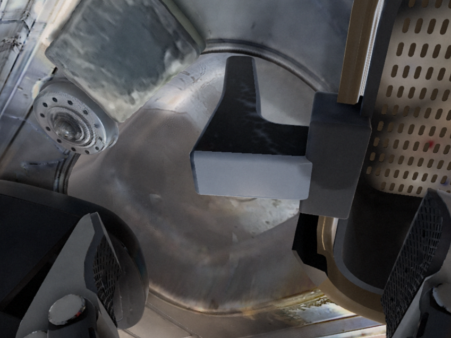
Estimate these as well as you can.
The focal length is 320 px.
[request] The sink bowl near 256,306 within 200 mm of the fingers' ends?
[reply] No
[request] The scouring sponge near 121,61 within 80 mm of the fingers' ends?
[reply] No
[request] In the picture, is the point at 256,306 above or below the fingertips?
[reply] Below
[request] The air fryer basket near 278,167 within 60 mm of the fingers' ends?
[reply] Yes
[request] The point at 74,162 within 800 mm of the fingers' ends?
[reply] Yes
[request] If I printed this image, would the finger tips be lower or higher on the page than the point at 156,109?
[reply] Lower
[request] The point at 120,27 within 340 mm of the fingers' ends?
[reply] Yes
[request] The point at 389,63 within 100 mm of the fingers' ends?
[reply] No
